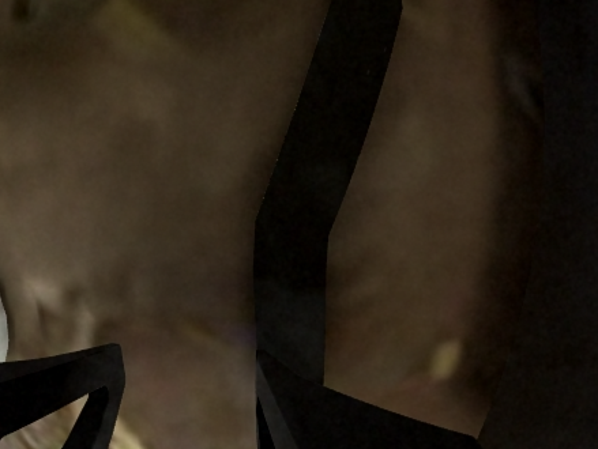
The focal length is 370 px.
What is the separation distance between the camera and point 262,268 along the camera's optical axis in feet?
0.341

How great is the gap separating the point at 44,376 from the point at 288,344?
0.235 feet

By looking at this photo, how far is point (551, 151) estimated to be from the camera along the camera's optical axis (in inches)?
3.15

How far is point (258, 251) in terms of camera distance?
0.338 ft

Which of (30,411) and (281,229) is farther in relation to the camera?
(281,229)

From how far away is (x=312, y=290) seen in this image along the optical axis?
0.349 ft

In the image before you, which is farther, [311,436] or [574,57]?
[574,57]

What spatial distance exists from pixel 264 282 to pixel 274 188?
27 mm

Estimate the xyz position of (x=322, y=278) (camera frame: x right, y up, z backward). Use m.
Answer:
(0.007, -0.016, -0.106)

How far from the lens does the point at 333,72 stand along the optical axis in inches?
3.71

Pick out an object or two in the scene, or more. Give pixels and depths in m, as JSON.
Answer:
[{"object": "long black strip", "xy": [281, 227], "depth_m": 0.102}]

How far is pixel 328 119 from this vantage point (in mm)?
97

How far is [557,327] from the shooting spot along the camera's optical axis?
76 mm

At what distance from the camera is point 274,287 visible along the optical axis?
0.346 feet

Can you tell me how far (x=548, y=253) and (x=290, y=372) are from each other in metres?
0.071

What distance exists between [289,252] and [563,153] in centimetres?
7.9

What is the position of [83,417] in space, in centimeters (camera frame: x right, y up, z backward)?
(-5.3, -5.2, -7.5)
